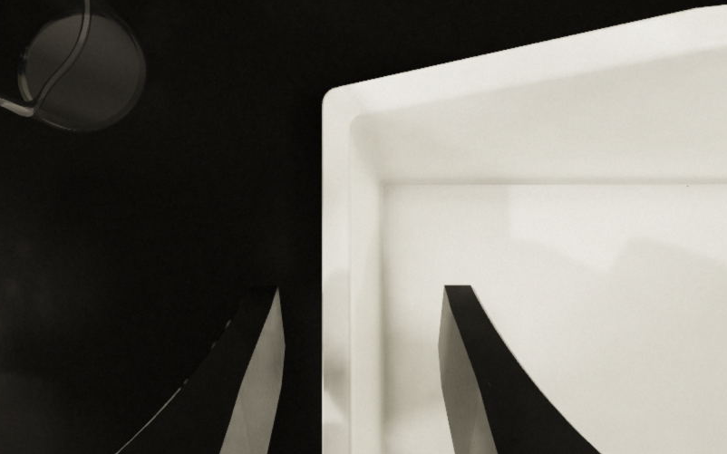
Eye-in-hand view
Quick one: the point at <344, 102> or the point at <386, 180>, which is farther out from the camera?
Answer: The point at <386, 180> is farther.
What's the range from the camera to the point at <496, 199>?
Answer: Somewhere near 8.5 in.
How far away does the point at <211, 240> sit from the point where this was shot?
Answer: 8.5 in, roughly.
